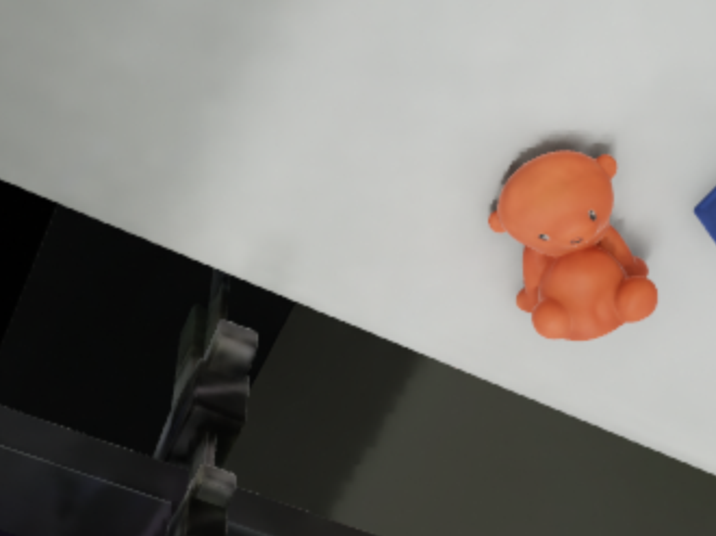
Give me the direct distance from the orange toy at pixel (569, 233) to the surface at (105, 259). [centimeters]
Estimated: 58.9 centimetres.
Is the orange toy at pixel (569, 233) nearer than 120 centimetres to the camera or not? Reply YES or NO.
YES.
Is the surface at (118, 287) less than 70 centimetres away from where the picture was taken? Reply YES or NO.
NO.
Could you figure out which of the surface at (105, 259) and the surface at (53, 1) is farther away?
The more distant is the surface at (105, 259).
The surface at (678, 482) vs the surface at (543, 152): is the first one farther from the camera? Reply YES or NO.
YES.
